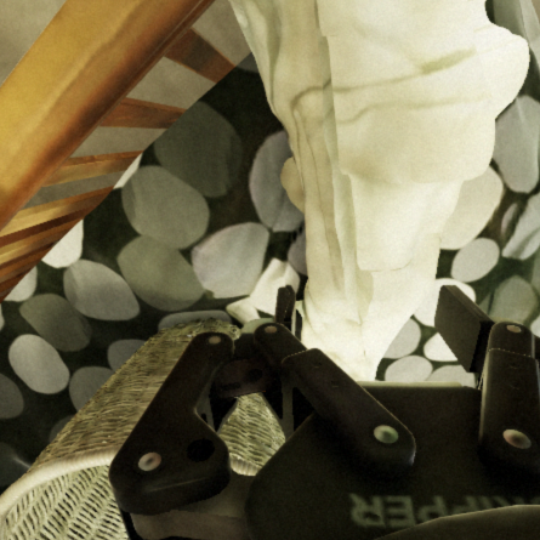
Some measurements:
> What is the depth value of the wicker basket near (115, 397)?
0.311 m
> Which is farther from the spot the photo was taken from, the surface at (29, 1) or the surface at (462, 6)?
the surface at (29, 1)
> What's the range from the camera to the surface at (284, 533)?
0.059 m
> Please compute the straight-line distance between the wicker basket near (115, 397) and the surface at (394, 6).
0.343 m
